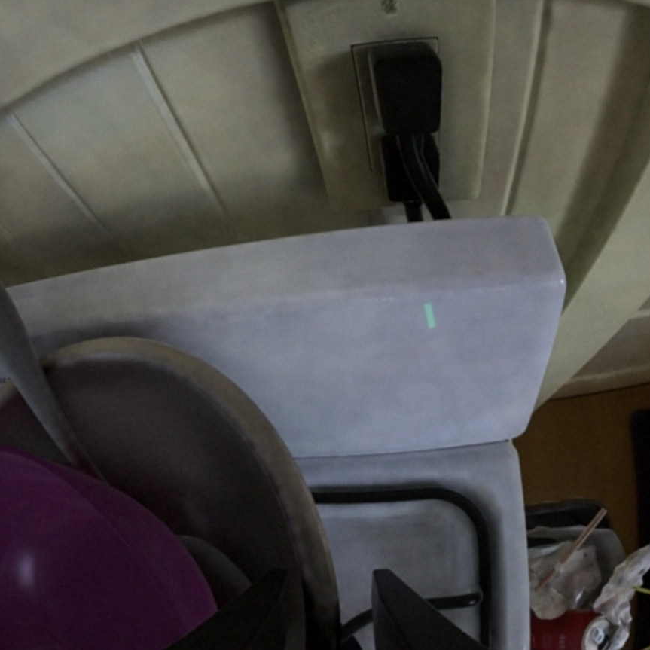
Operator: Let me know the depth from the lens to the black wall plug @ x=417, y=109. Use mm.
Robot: 126 millimetres.
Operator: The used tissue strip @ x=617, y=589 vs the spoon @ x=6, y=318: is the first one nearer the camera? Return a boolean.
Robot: False
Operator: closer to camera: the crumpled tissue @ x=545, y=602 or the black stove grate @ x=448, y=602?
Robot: The black stove grate.
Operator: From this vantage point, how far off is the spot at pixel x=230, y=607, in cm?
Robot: 6.3 centimetres.
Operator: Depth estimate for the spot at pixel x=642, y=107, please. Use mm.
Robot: 134 millimetres.
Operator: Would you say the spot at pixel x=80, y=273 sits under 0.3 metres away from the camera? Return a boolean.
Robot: True
